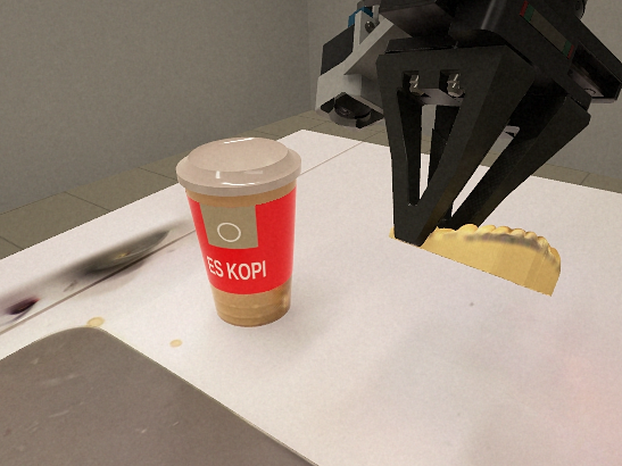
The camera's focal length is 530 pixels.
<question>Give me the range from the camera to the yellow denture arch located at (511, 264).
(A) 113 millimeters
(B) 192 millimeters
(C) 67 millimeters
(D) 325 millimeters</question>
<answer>B</answer>
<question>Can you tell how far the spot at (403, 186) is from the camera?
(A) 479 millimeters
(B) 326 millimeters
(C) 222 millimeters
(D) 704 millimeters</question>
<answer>C</answer>
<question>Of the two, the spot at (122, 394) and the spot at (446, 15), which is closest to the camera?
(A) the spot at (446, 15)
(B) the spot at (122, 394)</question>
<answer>A</answer>
